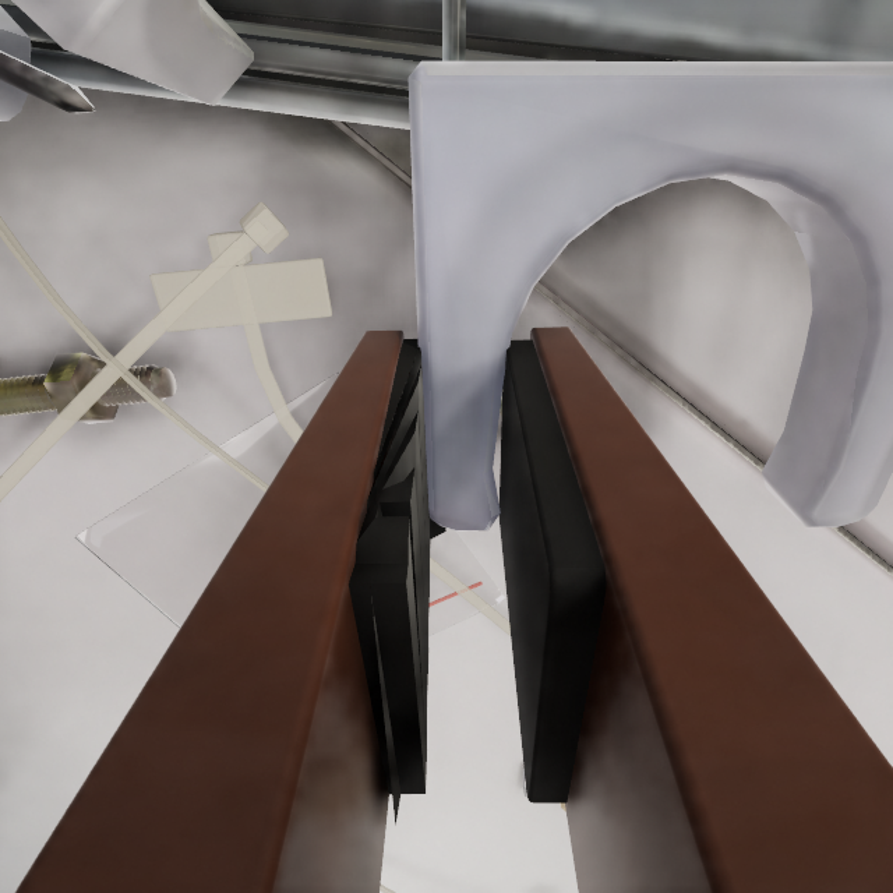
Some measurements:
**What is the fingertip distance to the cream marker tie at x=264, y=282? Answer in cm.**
Distance is 4.0 cm.

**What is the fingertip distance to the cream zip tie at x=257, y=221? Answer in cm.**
Distance is 4.0 cm.

